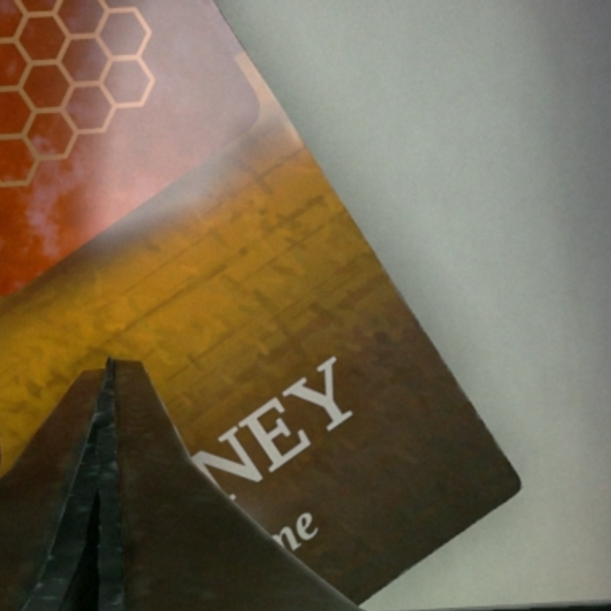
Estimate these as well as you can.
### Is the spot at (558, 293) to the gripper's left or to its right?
right

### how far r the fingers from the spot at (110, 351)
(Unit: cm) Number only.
2.0

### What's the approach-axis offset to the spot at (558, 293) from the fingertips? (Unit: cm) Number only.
3.8

